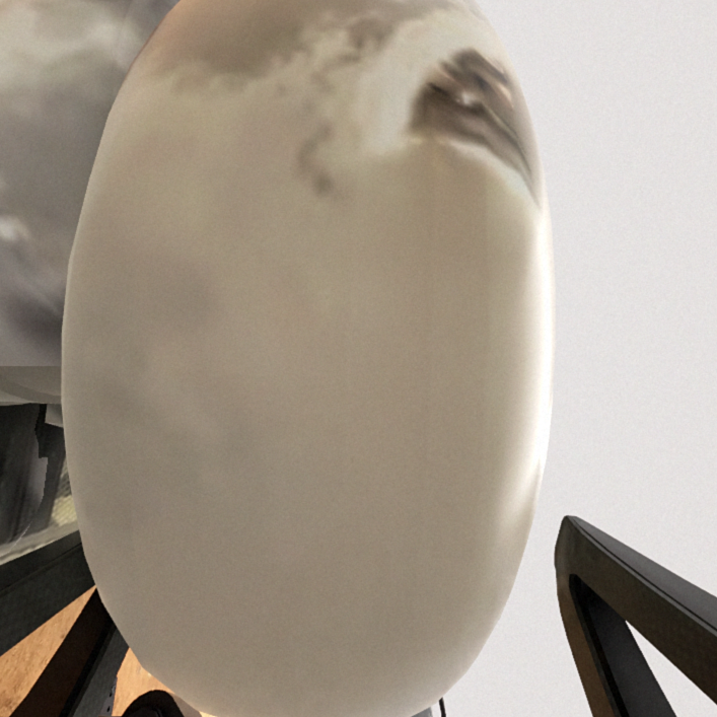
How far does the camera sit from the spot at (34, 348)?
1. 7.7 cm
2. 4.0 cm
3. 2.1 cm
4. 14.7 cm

1. 7.7 cm

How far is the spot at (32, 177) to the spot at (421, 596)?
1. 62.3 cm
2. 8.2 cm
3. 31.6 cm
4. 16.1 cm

2. 8.2 cm

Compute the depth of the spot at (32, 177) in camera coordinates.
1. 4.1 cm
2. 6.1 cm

2. 6.1 cm

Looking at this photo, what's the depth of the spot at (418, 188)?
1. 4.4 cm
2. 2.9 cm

1. 4.4 cm

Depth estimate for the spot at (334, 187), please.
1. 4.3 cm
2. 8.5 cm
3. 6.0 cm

1. 4.3 cm

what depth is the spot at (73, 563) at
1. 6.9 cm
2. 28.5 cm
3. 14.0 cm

1. 6.9 cm

